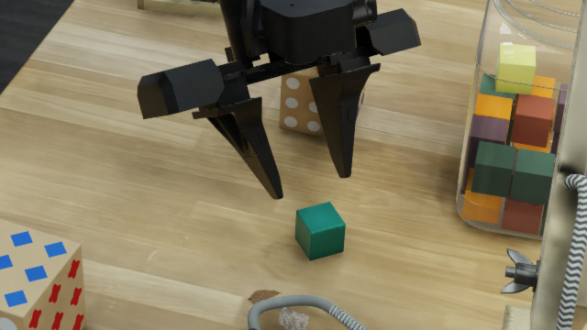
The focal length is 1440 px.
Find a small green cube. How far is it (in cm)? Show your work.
Location: (324, 227)
Edges: (313, 206), (327, 256)
Apparent size = sqrt((327 - 313)^2 + (256 - 206)^2) = 52 px
Physical size: about 3.5 cm
Distance = focal length * physical size / apparent size = 1440 * 3.5 / 52 = 96.9 cm
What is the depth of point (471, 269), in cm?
96.3
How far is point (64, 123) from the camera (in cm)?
107.0
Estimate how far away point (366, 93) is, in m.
1.114
